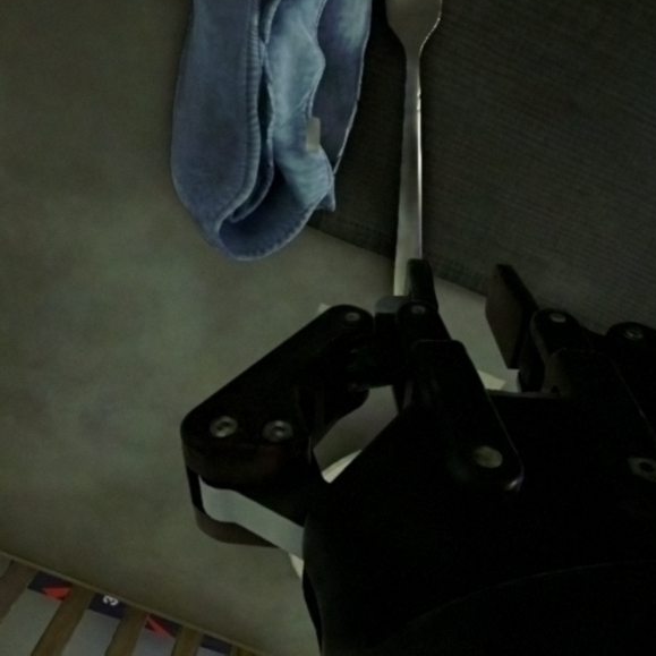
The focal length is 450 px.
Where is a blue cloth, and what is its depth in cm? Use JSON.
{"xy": [270, 22], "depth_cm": 14.9}
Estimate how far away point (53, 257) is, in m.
0.258
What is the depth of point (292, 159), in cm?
18.1
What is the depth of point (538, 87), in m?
0.210
